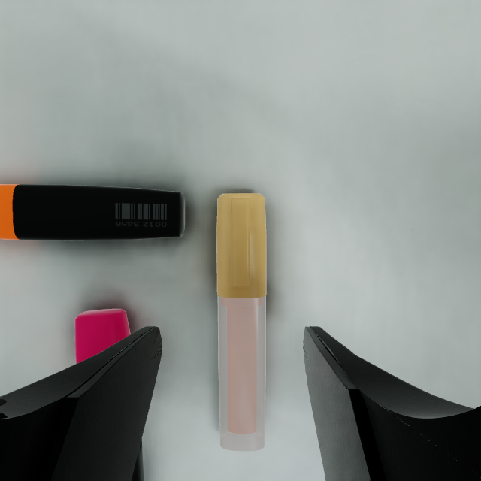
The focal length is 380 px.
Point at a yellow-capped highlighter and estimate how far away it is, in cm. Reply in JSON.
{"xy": [238, 329], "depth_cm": 16.5}
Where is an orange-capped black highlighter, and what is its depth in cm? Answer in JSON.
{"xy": [37, 202], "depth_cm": 16.5}
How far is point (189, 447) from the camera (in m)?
0.186
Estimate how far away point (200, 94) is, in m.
0.174
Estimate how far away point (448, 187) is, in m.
0.172
